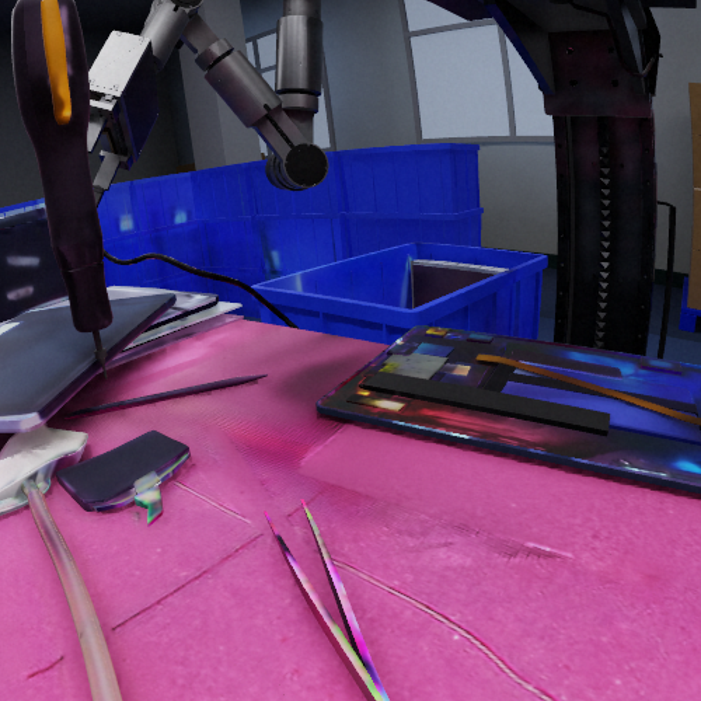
Input: Please compute the straight-line distance between the white crumpled cloth near (48, 459) and the spot at (537, 452). (Unit: millimeters) Answer in a sentence.
Output: It's about 239 millimetres.
Input: The white crumpled cloth near (48, 459) is how far from the camera? (Unit: millimeters) Tell me briefly.
Output: About 226 millimetres.
Input: Estimate depth: the spot at (522, 300). (Unit: millimeters) Tell me briefly.
Output: Looks like 1169 millimetres.
Input: camera to the spot at (454, 551) distance pls
(Unit: millimeters) Answer in a sentence.
Output: It's roughly 182 millimetres from the lens.
Input: Camera distance of the spot at (316, 62)? (Unit: millimeters) Tell me briefly.
Output: Depth: 649 millimetres.
Input: Are the camera and the spot at (543, 468) separated by more than 300 millimetres?
Output: no
Input: How far is the spot at (649, 154) from where the picture was taken? (Unit: millimeters) Answer in a sentence.
Output: The depth is 562 millimetres.
